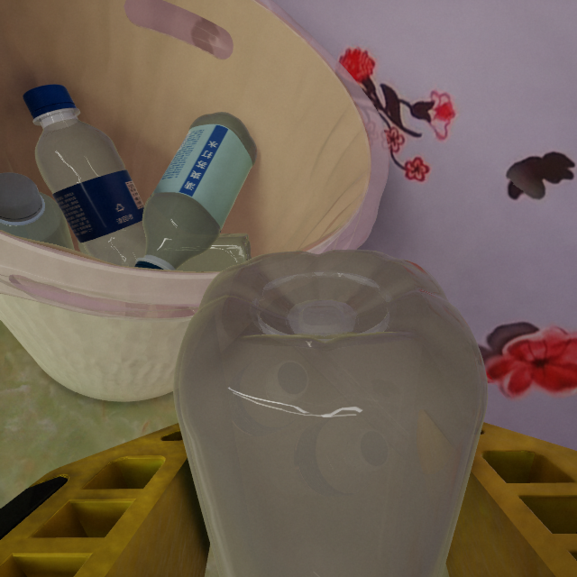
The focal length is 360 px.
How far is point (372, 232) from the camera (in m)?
0.37
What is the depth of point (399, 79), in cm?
28.1
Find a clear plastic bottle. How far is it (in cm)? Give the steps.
Position in the image: (326, 362)
Endpoints: (176, 413), (485, 413)
Apparent size = 485 − 176 = 309 px
True size ≈ 4.2 cm
Distance = focal length × true size ÷ apparent size = 360 × 4.2 ÷ 309 = 4.9 cm
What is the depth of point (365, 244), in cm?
38.4
